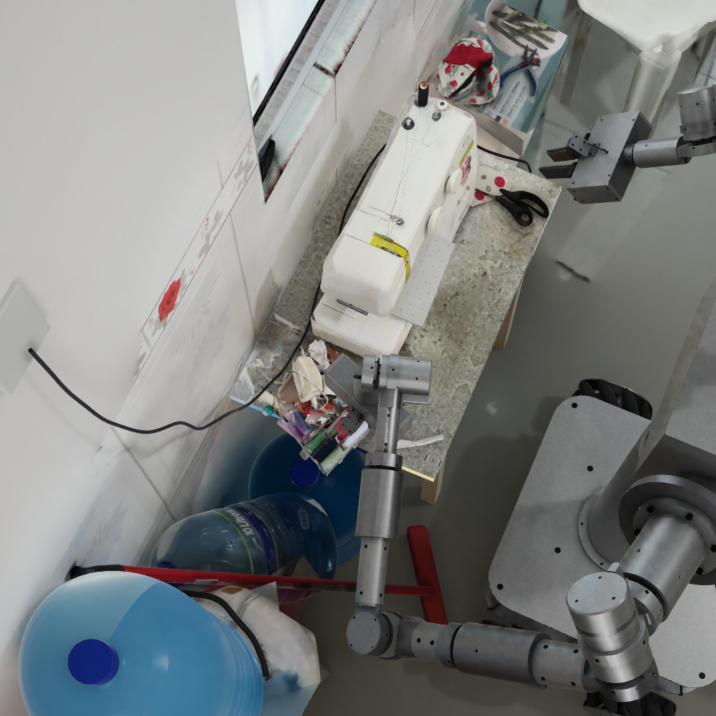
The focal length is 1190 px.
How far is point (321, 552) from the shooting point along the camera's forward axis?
2248 mm

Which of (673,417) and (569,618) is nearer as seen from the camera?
(673,417)

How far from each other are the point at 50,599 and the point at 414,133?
0.919 metres

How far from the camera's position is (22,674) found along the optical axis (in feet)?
4.870

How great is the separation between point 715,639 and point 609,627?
1.115 meters

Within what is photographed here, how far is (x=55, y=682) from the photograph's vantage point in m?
1.439

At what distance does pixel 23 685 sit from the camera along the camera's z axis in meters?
1.482

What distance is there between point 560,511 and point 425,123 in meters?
0.920

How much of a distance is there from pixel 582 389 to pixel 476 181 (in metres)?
0.683

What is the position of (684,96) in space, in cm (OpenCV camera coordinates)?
(48.4, -38.7, 176.6)

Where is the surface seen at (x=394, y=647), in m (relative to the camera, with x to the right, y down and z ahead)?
(0.050, 0.392, 1.614)

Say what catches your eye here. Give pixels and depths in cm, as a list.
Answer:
- white sewing machine [431, 179]: 189.7 cm
- dotted fabric scrap [494, 179]: 220.8 cm
- black cord [38, 360]: 116.9 cm
- red print fabric pouch [456, 82]: 247.6 cm

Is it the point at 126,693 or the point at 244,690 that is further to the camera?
the point at 244,690

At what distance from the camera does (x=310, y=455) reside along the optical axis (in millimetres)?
1995

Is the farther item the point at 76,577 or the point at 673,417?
the point at 76,577

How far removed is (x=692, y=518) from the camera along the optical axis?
1.469m

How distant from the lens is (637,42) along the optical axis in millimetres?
2675

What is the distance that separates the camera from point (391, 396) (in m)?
1.670
